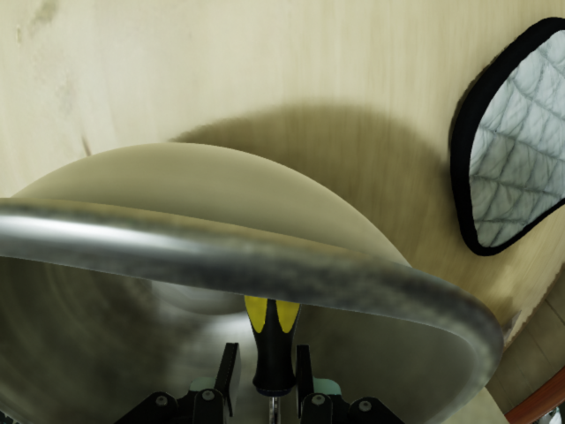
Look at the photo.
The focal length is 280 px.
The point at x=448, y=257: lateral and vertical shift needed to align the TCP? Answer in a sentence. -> Adjust 141mm right and 33mm up.
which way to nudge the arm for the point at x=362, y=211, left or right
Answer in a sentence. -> That's right.
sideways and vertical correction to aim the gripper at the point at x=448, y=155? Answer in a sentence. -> That's 109mm right and 111mm up.
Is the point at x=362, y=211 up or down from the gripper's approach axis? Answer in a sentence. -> It's up.
